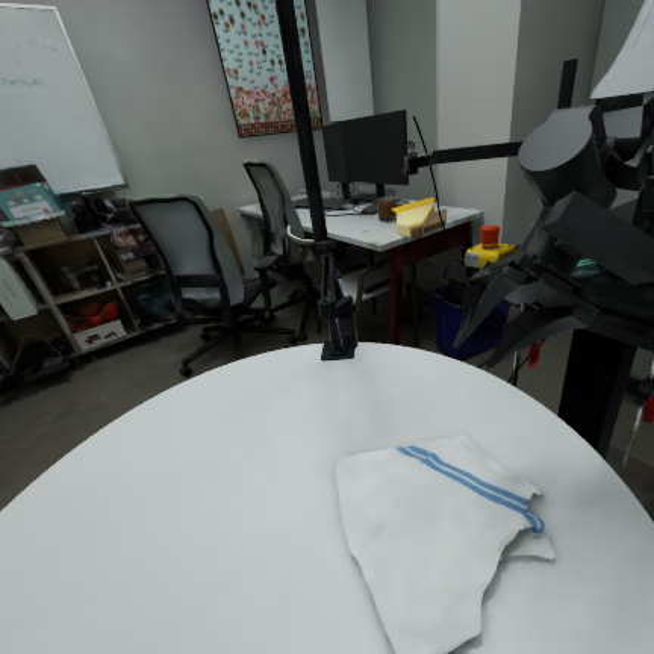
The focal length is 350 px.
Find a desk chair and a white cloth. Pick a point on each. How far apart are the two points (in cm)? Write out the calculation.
Desk chair: at (277, 223), depth ≈ 209.0 cm
White cloth: at (448, 538), depth ≈ 40.7 cm
Gap across the image ≈ 106.3 cm
Depth gap = 209.0 − 40.7 = 168.3 cm
Distance = √(gap across the image² + depth gap²) = √(106.3² + 168.3²) = 199.1 cm
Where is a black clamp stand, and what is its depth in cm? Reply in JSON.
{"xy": [317, 205], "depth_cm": 64.6}
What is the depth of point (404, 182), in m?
1.815
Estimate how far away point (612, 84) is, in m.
0.346
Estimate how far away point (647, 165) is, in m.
0.332
